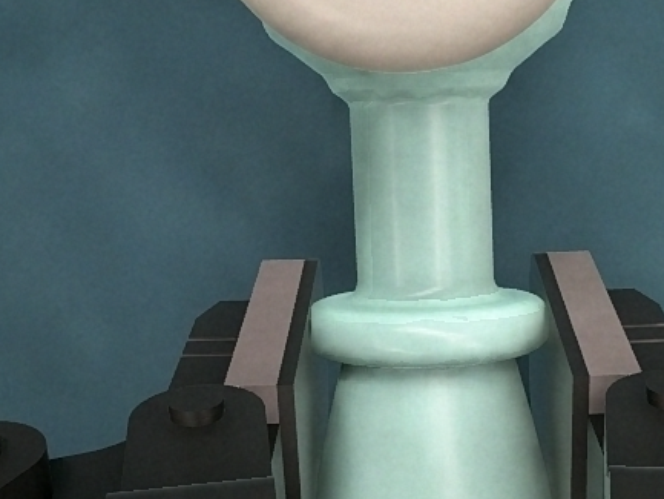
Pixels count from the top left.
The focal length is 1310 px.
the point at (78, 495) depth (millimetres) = 115
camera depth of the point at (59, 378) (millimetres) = 193
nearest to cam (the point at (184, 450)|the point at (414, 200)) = point at (184, 450)
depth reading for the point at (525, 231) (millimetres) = 189
